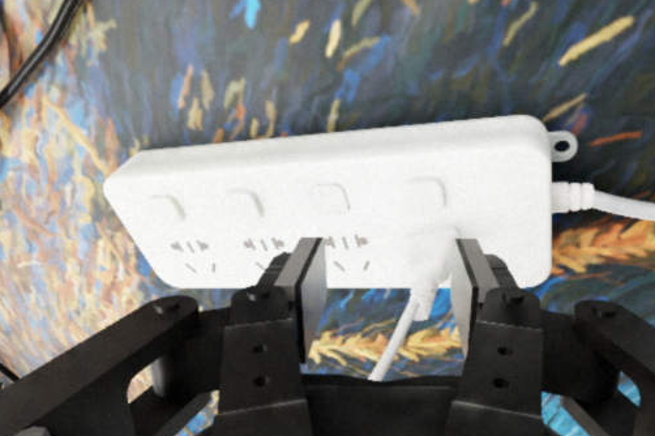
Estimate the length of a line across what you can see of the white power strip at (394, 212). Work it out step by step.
Actual size ≈ 22.1 cm
Edges: (132, 237), (593, 194)
Apparent size = √((593 - 132)² + (237 - 194)²) = 463 px
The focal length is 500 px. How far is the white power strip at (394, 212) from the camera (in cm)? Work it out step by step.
Depth = focal length · actual size / apparent size = 500 · 22.1 / 463 = 23.9 cm
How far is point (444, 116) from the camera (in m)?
0.210
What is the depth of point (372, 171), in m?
0.201
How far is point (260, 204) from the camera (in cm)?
22.4
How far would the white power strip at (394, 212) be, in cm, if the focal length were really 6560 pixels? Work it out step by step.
Depth = focal length · actual size / apparent size = 6560 · 22.1 / 463 = 313.1 cm
